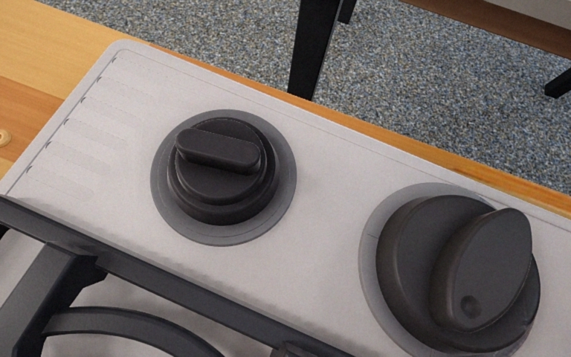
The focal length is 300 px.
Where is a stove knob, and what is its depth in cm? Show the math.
Position in the image: (226, 190)
Opposite edges: (167, 171), (280, 171)
Span in the image = 280 - 167 = 113 px
Actual span ≈ 3.6 cm
Distance from the camera = focal length × actual span / span in the image = 300 × 3.6 / 113 = 9.6 cm
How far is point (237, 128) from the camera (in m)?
0.097
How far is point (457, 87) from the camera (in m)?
0.829
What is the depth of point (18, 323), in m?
0.071
